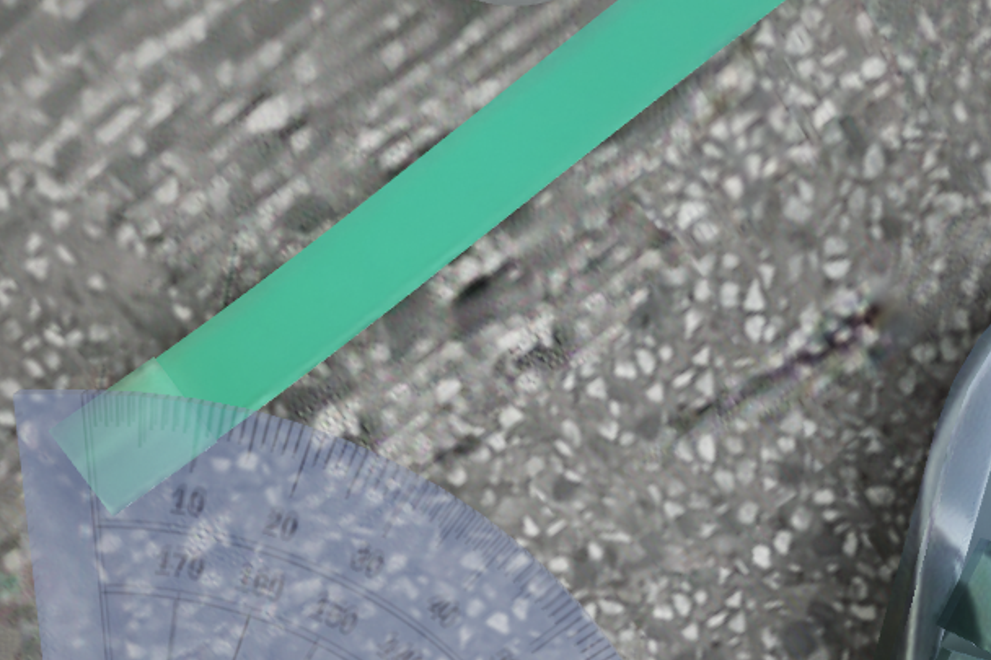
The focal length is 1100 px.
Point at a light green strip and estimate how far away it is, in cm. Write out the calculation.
Pixel: (585, 75)
Endpoints: (508, 87), (570, 167)
Span in the image = √((570 - 508)² + (167 - 87)²) = 101 px
True span ≈ 1.5 cm
Depth = focal length × true span / span in the image = 1100 × 1.5 / 101 = 16.3 cm
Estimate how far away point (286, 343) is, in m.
0.167
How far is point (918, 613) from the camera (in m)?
0.173
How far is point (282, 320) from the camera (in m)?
0.166
